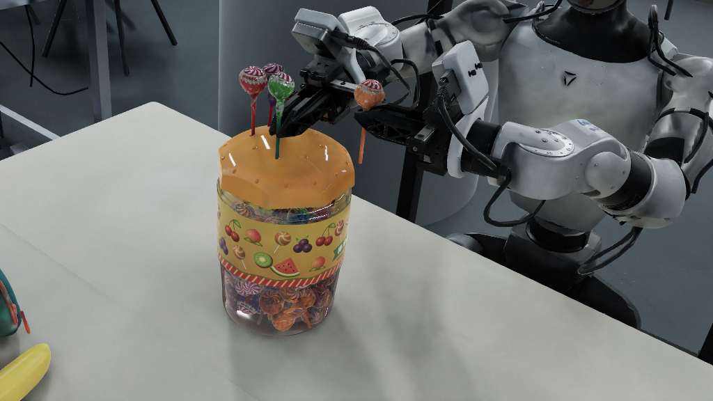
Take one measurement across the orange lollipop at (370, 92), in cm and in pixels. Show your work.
True span: about 2.8 cm
Endpoints: (356, 102), (381, 85)
Span in the image = sqrt((381 - 356)^2 + (102 - 85)^2) = 30 px
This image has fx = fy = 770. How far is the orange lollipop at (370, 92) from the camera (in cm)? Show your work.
Depth = focal length * true span / span in the image = 770 * 2.8 / 30 = 71.9 cm
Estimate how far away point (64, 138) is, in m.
1.241
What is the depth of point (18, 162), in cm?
116.1
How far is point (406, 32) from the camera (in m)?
1.042
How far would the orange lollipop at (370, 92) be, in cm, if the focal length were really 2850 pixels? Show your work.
Depth = focal length * true span / span in the image = 2850 * 2.8 / 30 = 266.0 cm
